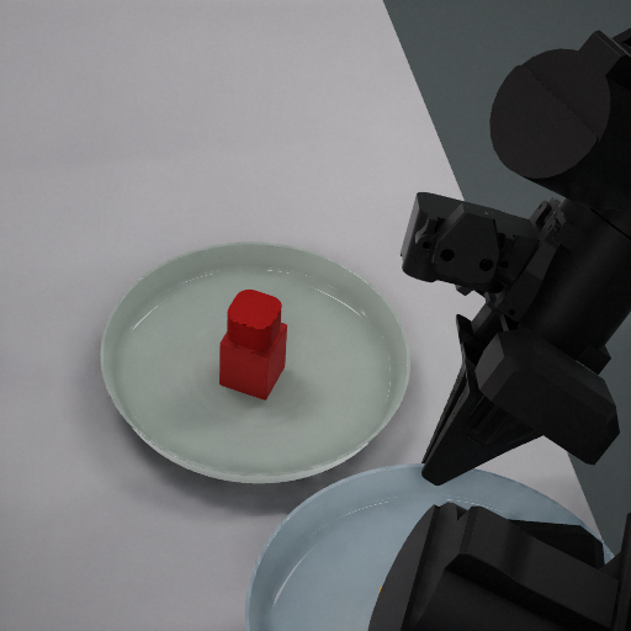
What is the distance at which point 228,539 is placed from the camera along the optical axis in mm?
902

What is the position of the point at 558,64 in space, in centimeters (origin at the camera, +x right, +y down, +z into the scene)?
(10.2, -10.5, 69.5)

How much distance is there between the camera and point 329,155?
3.683 feet

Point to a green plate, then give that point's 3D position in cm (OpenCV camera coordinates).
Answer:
(174, 350), at (-8.4, 2.1, 98.6)

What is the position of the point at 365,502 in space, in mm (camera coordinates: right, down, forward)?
(25, 92, 814)

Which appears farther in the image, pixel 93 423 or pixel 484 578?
pixel 93 423

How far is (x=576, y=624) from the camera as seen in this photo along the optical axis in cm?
50.4

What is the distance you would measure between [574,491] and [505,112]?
304 mm

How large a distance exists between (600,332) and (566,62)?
0.139 meters

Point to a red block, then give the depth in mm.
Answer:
(252,371), 948 mm

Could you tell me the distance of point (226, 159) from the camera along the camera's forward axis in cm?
111.5

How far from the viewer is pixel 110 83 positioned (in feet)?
3.823

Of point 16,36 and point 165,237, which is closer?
point 165,237

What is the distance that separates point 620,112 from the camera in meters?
0.682

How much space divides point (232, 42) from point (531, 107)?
0.540 meters

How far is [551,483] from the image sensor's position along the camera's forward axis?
3.079 ft

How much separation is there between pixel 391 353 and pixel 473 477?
7.29 inches

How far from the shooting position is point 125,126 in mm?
1134

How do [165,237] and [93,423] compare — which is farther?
[165,237]
